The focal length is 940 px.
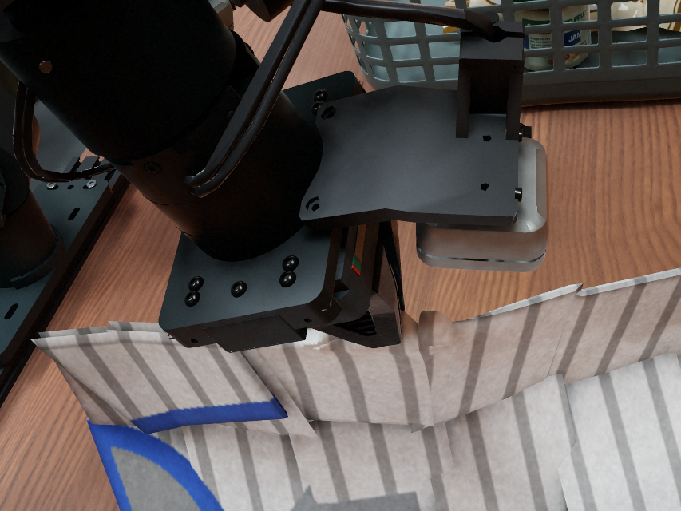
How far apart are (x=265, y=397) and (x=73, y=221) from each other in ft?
1.23

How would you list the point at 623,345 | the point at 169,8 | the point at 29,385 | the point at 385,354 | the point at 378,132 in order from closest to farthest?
the point at 169,8 < the point at 378,132 < the point at 385,354 < the point at 623,345 < the point at 29,385

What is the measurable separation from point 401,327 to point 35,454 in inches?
13.70

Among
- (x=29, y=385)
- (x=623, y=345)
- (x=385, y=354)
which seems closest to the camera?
(x=385, y=354)

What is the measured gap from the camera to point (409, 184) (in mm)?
288

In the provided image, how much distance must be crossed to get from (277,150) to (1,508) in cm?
41.1

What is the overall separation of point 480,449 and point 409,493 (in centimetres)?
4.4

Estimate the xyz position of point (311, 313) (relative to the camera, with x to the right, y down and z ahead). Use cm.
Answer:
(-0.9, 1.8, 29.6)

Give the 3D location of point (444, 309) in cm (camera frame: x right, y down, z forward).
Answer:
(7.2, 3.7, 64.8)

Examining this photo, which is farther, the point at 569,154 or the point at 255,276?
the point at 569,154

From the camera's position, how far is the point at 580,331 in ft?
1.52

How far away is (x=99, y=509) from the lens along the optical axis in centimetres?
58.4

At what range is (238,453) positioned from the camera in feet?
1.67

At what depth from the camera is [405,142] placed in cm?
29.8

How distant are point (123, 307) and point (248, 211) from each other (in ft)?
1.46

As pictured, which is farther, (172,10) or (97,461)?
(97,461)

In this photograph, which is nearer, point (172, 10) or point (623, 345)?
point (172, 10)

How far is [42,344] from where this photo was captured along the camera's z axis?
19.06 inches

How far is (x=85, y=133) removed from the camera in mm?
273

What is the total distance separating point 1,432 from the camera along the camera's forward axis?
0.65 m

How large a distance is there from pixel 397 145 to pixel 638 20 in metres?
0.48

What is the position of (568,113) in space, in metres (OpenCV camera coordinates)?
(0.191, -0.119, 0.784)

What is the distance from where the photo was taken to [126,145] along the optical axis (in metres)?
0.27
